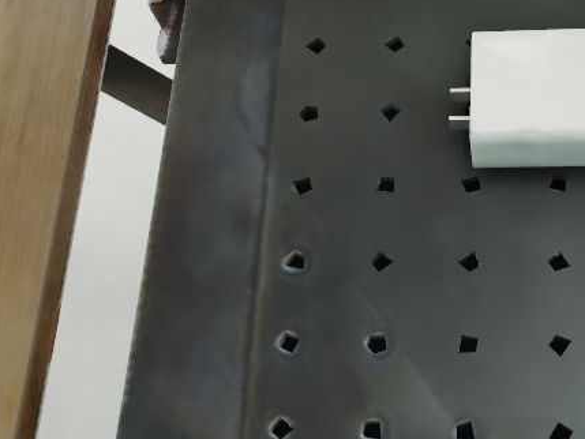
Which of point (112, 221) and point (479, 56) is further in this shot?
point (112, 221)

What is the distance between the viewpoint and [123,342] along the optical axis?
3.972ft

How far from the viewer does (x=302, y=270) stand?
0.398 m

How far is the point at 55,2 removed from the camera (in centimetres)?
48.3

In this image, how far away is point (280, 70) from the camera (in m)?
0.432

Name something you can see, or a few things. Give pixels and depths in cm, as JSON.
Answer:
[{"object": "white power adapter", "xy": [584, 104], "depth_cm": 38.5}]

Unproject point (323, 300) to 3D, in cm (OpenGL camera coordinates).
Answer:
(0.9, -2.3, -39.3)

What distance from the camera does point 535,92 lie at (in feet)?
1.278

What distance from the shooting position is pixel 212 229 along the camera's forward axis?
0.424m

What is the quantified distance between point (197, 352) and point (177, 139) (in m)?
0.074

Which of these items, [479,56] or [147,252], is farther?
[147,252]

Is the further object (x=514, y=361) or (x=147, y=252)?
(x=147, y=252)

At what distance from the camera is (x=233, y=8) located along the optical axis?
46.1 centimetres

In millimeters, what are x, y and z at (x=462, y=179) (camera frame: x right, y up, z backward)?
(50, 12, -403)

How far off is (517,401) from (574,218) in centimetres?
5.8

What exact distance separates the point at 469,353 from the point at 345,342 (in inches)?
1.38

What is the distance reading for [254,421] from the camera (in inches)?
14.94

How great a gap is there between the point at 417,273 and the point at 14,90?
16.3cm
